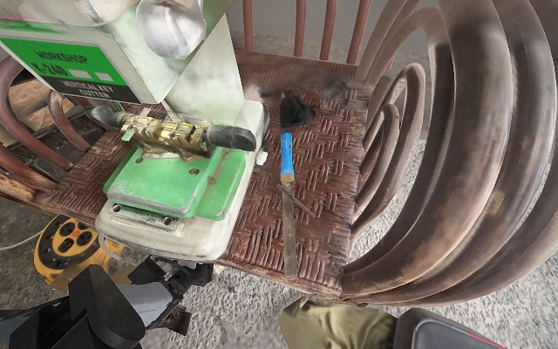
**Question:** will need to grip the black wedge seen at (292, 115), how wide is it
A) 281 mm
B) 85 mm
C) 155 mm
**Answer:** B) 85 mm

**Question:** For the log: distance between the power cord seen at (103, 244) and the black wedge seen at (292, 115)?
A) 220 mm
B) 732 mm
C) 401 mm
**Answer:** C) 401 mm

